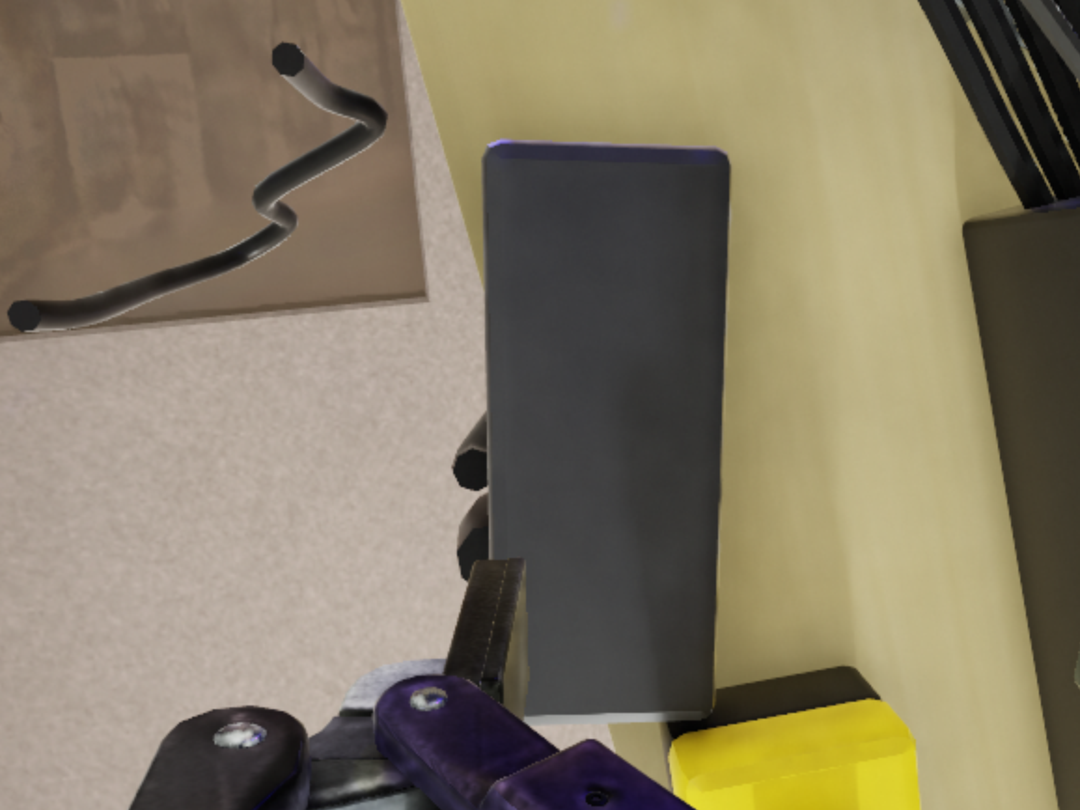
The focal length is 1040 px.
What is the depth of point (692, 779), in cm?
28.1
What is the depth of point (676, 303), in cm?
27.2
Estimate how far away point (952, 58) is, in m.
0.262
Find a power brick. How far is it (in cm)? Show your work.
Position in the image: (609, 303)
Edge pixels: (607, 142), (607, 724)
Apparent size = 724 - 142 = 582 px
Physical size ≈ 15.7 cm
Depth = focal length · physical size / apparent size = 1040 · 15.7 / 582 = 28.1 cm
